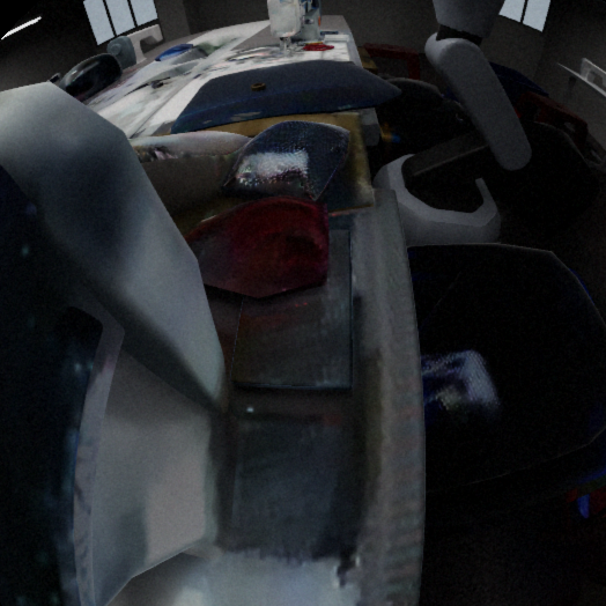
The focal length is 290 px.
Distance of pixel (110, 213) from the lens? 0.071 metres
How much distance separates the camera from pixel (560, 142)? 0.847 metres
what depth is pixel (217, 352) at 0.165 metres
